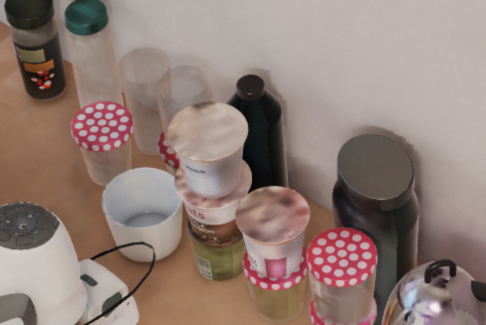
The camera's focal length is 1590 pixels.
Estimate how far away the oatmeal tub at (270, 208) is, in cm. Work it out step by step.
True size ≈ 10.4 cm
Edges: (263, 188), (292, 272)
Size in the image = √((292 − 263)² + (272 − 188)²) = 89 px
Depth = focal length × true size ÷ size in the image = 1590 × 10.4 ÷ 89 = 185.8 cm
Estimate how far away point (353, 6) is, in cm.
174.0
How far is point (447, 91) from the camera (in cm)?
172.4
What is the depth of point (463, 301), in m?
1.671
